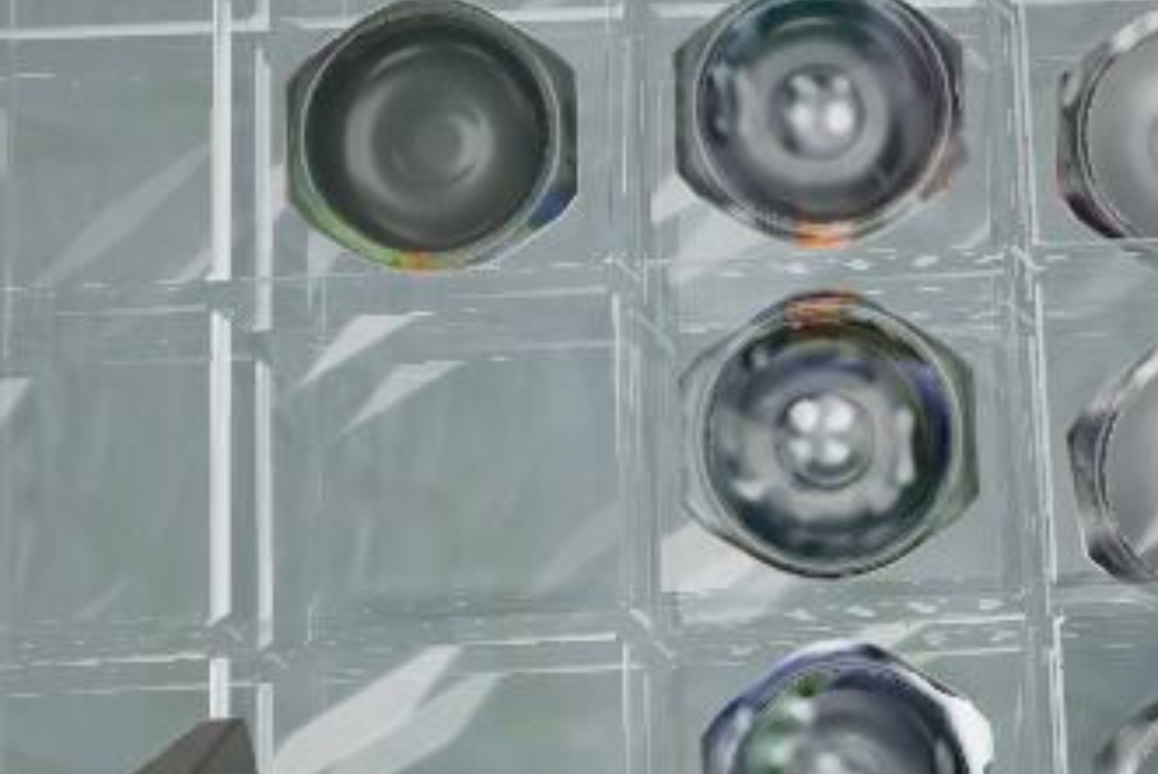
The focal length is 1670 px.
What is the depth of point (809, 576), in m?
0.288
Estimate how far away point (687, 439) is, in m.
0.291
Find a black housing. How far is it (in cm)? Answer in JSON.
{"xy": [834, 113], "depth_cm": 30.6}
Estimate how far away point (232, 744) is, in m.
0.106
